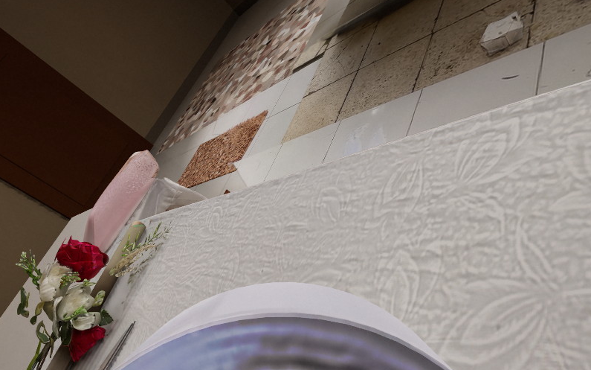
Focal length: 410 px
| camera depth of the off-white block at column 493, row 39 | 102.0 cm |
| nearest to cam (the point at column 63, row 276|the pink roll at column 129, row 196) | the point at column 63, row 276 |
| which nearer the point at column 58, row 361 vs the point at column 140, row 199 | the point at column 58, row 361 |
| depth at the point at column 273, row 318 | 6.0 cm |
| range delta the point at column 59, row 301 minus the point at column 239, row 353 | 44.5 cm |
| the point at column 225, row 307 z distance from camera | 6.9 cm |
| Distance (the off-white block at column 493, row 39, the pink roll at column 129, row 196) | 95.1 cm |
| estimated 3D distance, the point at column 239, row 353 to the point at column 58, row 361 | 60.3 cm |
